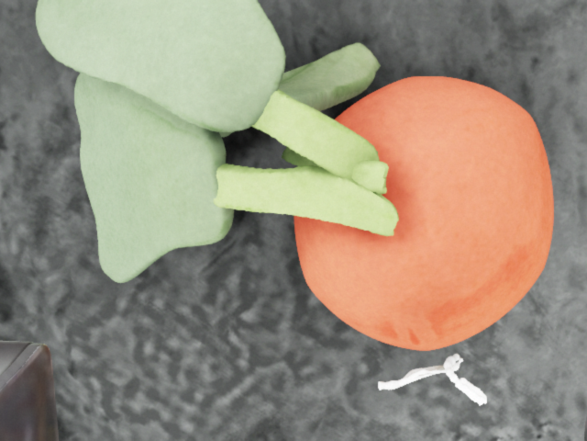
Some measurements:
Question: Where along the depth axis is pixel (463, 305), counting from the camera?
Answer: approximately 18.7 centimeters

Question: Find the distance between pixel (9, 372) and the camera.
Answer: approximately 9.8 centimeters

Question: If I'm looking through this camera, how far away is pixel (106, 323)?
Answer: approximately 25.8 centimeters

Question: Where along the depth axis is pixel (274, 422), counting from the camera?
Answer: approximately 26.9 centimeters

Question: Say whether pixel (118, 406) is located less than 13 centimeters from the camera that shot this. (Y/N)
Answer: N

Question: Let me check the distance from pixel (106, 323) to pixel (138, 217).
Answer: approximately 6.5 centimeters

